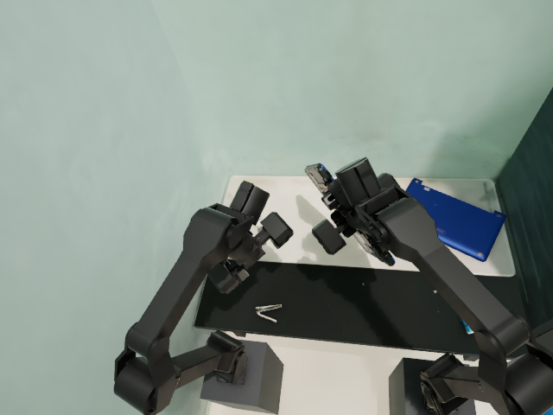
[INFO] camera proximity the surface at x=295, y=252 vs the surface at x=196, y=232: surface at x=196, y=232
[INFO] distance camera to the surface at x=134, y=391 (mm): 505
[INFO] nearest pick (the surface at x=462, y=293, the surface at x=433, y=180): surface at x=462, y=293
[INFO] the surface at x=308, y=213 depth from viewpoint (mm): 1065
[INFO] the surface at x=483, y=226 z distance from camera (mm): 951
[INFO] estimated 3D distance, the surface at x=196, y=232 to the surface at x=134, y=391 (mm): 237
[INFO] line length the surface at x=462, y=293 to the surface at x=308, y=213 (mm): 641
